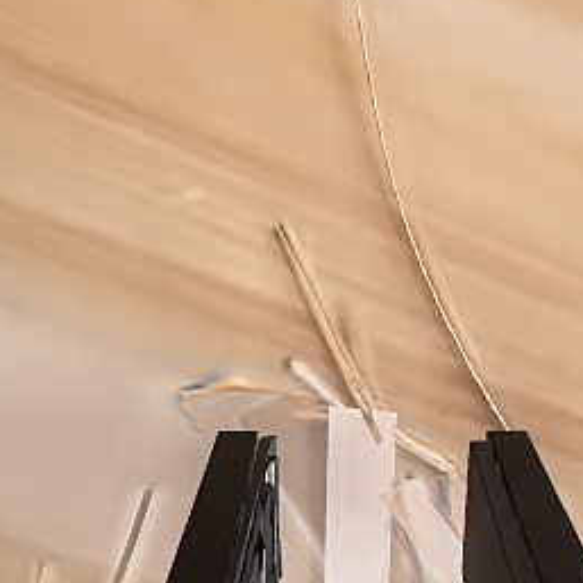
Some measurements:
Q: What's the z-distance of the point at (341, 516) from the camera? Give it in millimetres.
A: The depth of the point at (341, 516) is 131 millimetres.
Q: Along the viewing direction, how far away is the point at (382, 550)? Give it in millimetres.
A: The point at (382, 550) is at a depth of 133 millimetres.
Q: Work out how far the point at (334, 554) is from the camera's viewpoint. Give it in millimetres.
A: From the lens, the point at (334, 554) is about 135 millimetres away.
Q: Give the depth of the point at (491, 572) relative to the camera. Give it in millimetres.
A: The point at (491, 572) has a depth from the camera of 91 millimetres.
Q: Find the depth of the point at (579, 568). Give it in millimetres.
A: Measured from the camera, the point at (579, 568) is 79 millimetres away.
